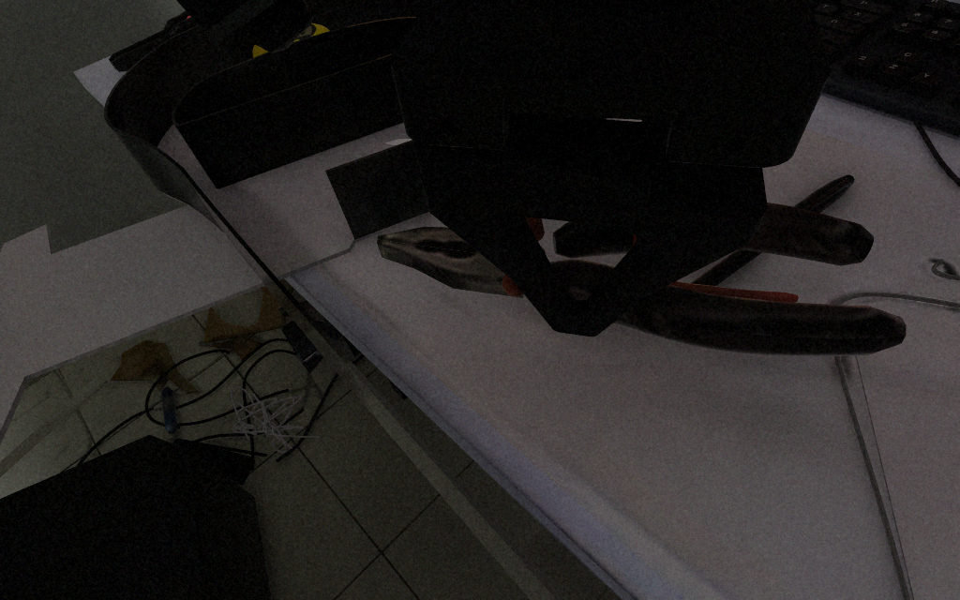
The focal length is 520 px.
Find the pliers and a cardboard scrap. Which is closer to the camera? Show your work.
Pliers: at (803, 330), depth ≈ 14.4 cm
Cardboard scrap: at (135, 367), depth ≈ 120.3 cm
Depths: 14.4 < 120.3
Answer: pliers
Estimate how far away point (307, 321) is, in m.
0.21
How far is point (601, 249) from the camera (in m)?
0.18
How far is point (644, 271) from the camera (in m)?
0.12
